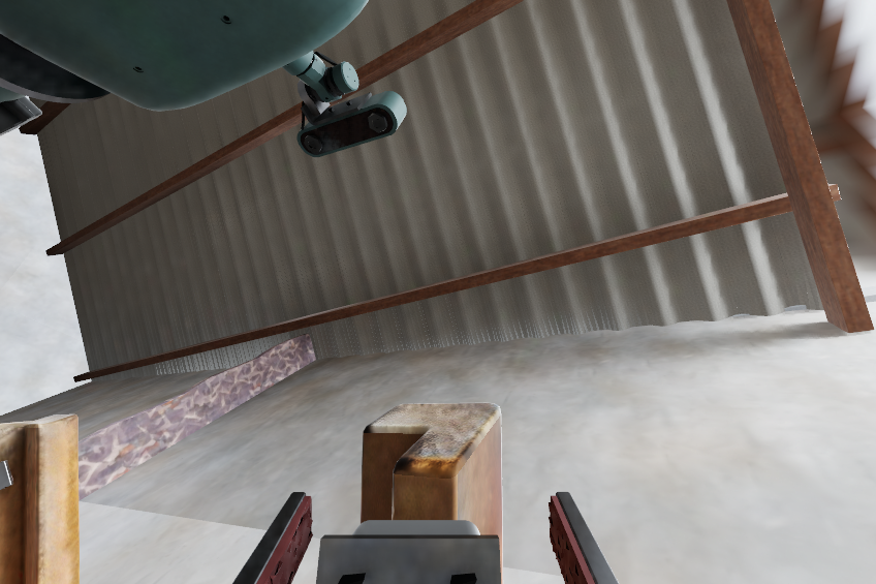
gripper line-up move for pixel x=85, y=25: left 26.8 cm; up 26.6 cm
